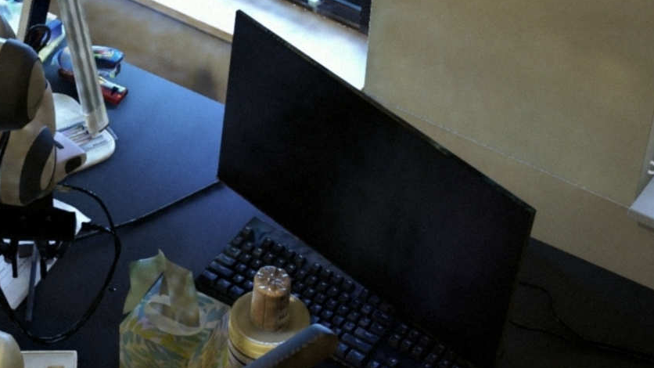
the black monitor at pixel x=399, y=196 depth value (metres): 2.81
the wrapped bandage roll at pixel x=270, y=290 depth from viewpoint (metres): 2.67
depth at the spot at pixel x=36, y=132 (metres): 2.74
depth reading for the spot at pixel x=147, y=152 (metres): 3.27
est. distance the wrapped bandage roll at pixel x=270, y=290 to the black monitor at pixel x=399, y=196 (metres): 0.25
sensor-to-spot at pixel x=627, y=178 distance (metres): 3.16
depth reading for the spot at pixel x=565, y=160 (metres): 3.20
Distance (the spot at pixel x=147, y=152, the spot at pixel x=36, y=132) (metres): 0.54
